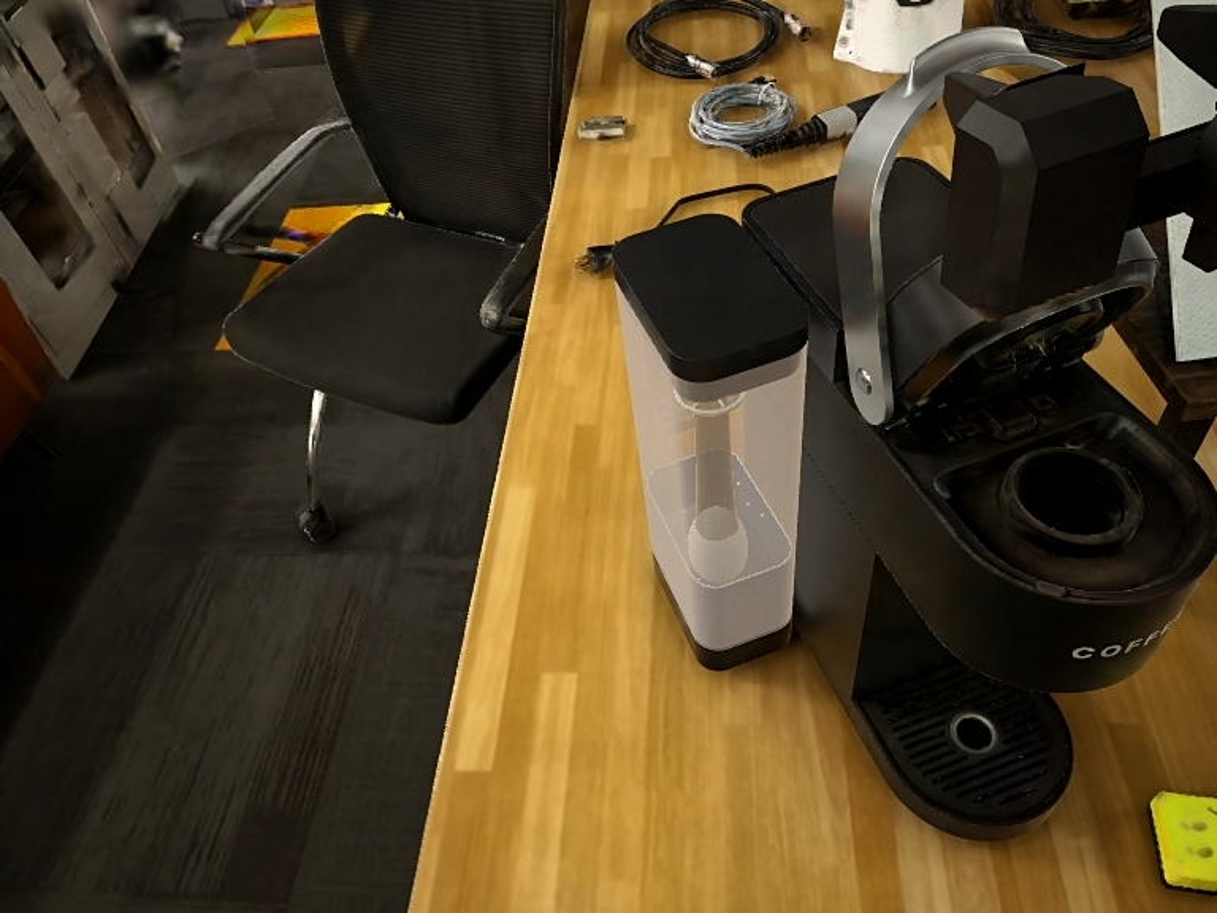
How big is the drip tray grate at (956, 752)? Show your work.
Real span ≈ 11.0 cm
Edges: (903, 774), (1055, 713)
Span in the image = √((1055 − 903)² + (774 − 713)²) = 164 px
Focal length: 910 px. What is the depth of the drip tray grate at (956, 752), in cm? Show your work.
Depth = focal length × real span ÷ span in the image = 910 × 11.0 ÷ 164 = 61.0 cm
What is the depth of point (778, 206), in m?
0.52
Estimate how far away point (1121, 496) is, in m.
0.41
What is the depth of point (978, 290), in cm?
26.3
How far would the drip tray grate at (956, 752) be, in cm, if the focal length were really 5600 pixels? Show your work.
Depth = focal length × real span ÷ span in the image = 5600 × 11.0 ÷ 164 = 375.6 cm
